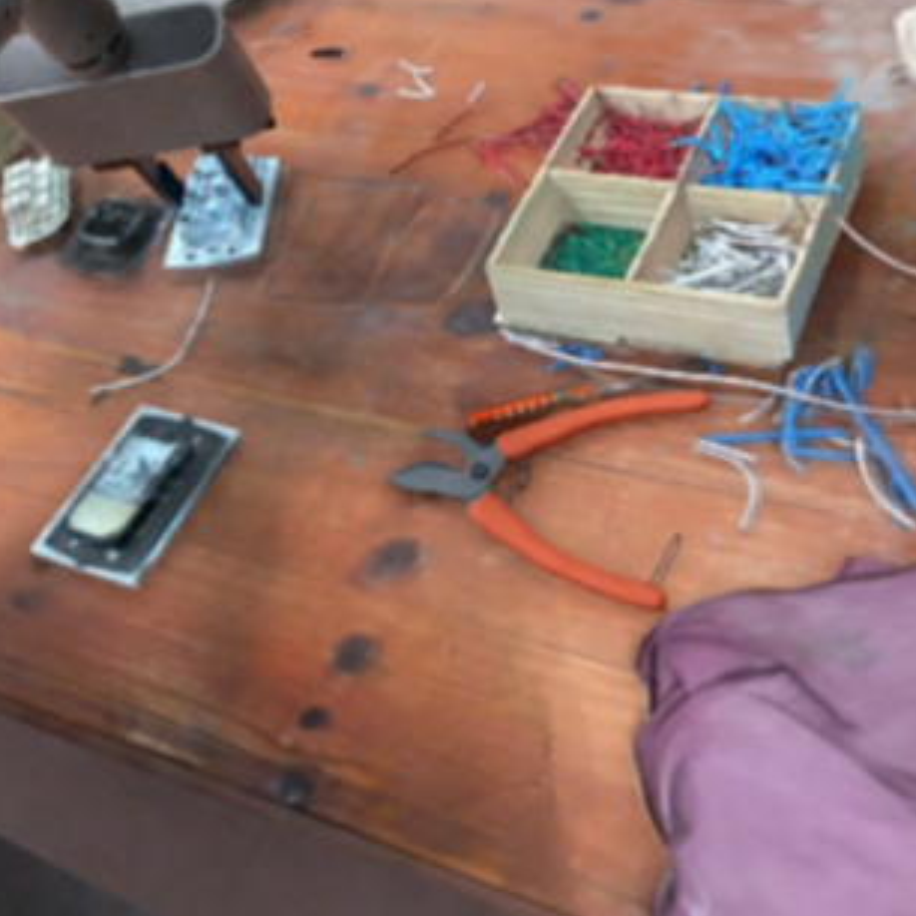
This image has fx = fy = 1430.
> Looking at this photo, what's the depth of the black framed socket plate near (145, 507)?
34.0 inches, roughly.
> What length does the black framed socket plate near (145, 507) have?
Best guess, 4.8 inches.
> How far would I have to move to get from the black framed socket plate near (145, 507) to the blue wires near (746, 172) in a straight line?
Approximately 17.1 inches.
